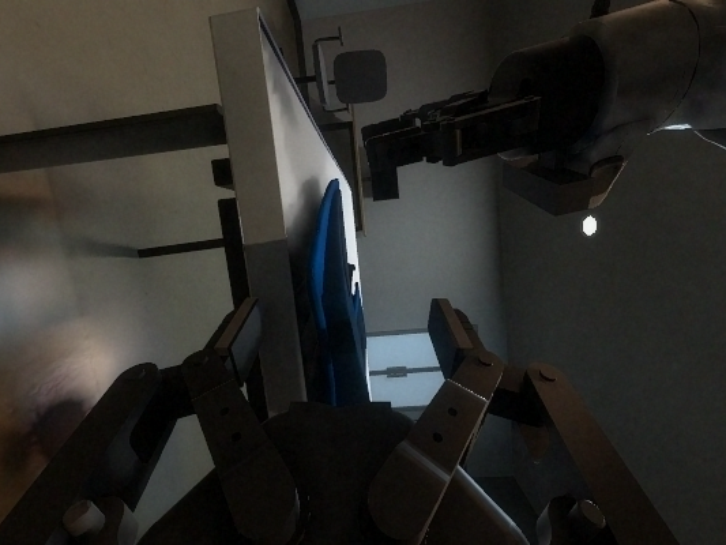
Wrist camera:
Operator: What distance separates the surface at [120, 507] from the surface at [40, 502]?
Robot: Around 1.5 cm
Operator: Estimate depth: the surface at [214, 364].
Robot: Around 9.4 cm
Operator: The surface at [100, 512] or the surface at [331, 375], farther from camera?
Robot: The surface at [331, 375]
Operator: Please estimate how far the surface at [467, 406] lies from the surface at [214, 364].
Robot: Around 8.3 cm
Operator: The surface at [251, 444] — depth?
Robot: Around 6.5 cm
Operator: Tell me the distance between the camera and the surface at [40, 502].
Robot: Around 5.8 cm
